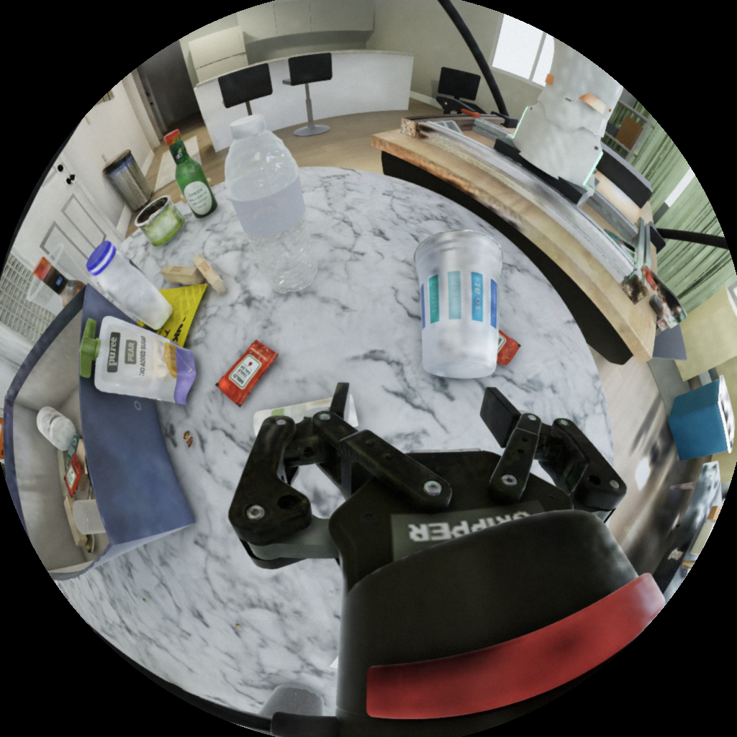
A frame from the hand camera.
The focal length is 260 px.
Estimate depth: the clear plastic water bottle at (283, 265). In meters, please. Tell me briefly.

Close to 0.239 m.

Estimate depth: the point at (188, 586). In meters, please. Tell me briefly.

Close to 0.169 m.

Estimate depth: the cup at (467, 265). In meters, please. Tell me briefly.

Close to 0.205 m.

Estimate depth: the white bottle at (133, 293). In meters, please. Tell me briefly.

Close to 0.198 m.

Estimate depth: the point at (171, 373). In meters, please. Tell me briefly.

Close to 0.212 m.

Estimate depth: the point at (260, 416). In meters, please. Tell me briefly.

Close to 0.210 m.

